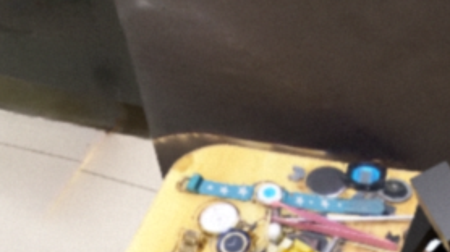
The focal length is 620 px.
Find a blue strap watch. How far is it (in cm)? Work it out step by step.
Position in the image: (332, 207)
Edge pixels: (255, 194), (385, 207)
Size in the image = √((385 - 255)² + (207 - 194)²) = 131 px
Real size ≈ 13.0 cm
Depth = focal length × real size / size in the image = 620 × 13.0 / 131 = 61.5 cm
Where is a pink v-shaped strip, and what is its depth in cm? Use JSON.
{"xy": [343, 231], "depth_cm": 58.8}
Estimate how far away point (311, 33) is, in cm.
65.2
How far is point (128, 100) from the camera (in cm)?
102.0
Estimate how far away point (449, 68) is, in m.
0.632
